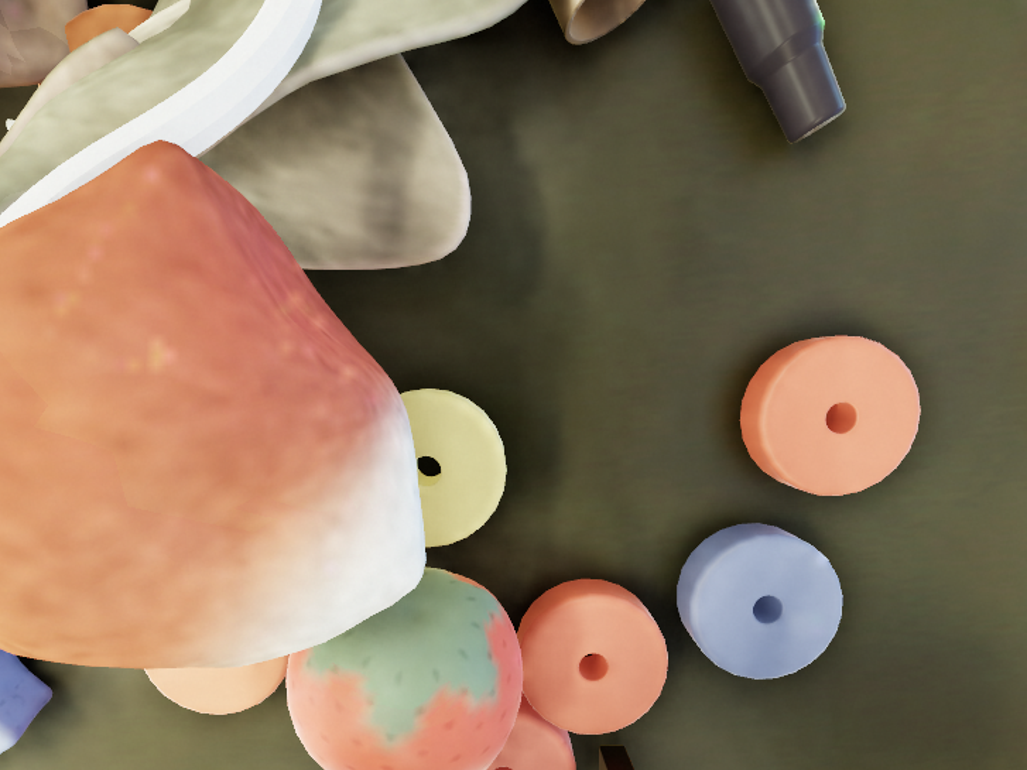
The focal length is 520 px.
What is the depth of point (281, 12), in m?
0.074
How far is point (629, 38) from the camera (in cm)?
11.7
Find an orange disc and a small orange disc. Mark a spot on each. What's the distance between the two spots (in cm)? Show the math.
Orange disc: at (615, 612), depth ≈ 12.3 cm
Small orange disc: at (844, 411), depth ≈ 12.1 cm
Difference in the image plane ≈ 7.2 cm
Depth difference = 12.3 - 12.1 = 0.2 cm
Straight-line distance = √(difference in the image plane² + depth difference²) = √(7.2² + 0.2²) = 7.2 cm
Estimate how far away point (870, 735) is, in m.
0.141
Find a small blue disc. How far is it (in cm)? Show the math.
Pixel: (767, 619)
Opposite edges: (701, 542), (816, 657)
Apparent size = √((816 - 701)² + (657 - 542)²) = 163 px
Real size ≈ 3.8 cm
Depth = focal length × real size / apparent size = 520 × 3.8 / 163 = 12.1 cm
